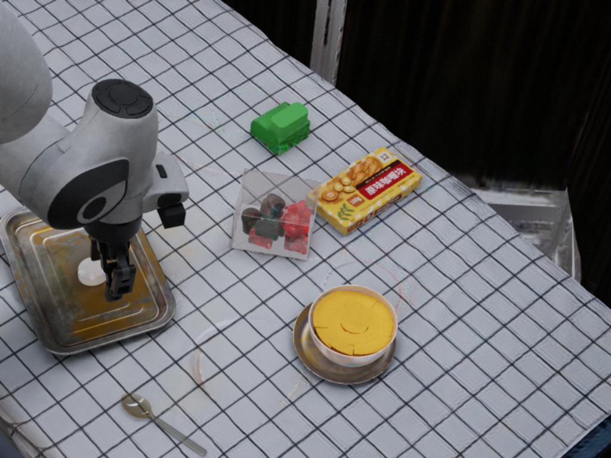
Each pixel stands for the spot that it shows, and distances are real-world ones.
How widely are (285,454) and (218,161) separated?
19.45 inches

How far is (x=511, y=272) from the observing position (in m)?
1.805

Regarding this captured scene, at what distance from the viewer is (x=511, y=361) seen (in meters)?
1.710

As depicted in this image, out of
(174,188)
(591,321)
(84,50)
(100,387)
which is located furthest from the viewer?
(84,50)

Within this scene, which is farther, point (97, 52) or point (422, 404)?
point (97, 52)

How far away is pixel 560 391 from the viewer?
1.688 metres

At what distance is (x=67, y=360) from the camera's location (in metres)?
1.653

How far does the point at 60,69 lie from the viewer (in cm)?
197.7

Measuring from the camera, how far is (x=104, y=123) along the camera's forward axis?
4.551 ft

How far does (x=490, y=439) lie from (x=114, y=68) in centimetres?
82.7

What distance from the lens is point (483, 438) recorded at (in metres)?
1.633

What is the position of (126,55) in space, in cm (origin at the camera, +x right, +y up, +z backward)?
(-28.2, 27.3, -200.7)

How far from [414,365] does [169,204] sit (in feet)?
1.323

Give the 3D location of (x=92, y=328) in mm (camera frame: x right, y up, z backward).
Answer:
(-282, -131, -1685)

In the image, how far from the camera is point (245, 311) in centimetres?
172.6

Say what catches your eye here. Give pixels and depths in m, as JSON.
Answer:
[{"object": "bowl", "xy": [329, 354], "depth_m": 1.637}, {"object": "green toy block", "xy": [267, 129], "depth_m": 1.890}, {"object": "clear plastic box", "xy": [281, 202], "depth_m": 1.749}, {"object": "spoon", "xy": [132, 403], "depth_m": 1.620}]

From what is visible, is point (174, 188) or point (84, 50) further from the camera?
point (84, 50)

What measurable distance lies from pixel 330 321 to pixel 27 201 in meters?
0.460
